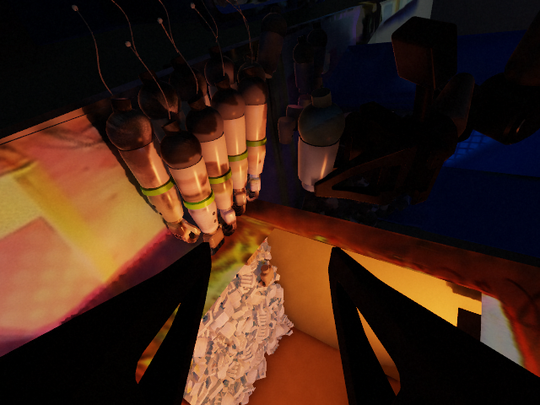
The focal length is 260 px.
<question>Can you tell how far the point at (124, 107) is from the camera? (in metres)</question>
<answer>0.210</answer>
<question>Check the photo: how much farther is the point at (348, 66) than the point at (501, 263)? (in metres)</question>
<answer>0.338</answer>
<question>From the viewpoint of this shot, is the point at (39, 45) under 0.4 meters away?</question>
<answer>no</answer>
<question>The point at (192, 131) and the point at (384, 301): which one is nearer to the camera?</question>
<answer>point at (384, 301)</answer>
